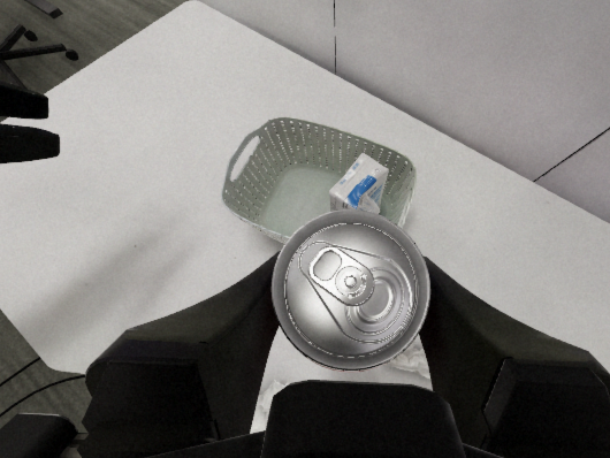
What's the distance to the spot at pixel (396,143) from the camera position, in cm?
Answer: 39.8 cm from the camera.
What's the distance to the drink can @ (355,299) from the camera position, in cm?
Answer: 8.4 cm from the camera.
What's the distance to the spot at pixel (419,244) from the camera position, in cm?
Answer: 33.8 cm from the camera.
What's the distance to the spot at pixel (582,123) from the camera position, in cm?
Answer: 23.7 cm from the camera.
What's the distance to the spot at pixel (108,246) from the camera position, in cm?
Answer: 42.3 cm from the camera.
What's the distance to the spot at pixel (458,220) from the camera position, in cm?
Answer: 33.8 cm from the camera.
